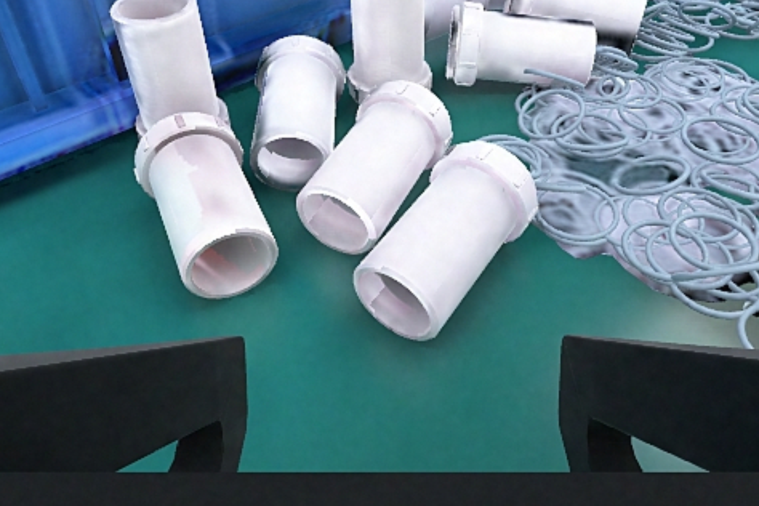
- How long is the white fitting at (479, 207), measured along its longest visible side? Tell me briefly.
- Roughly 54 mm at its longest.
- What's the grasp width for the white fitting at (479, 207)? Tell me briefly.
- Roughly 24 mm.
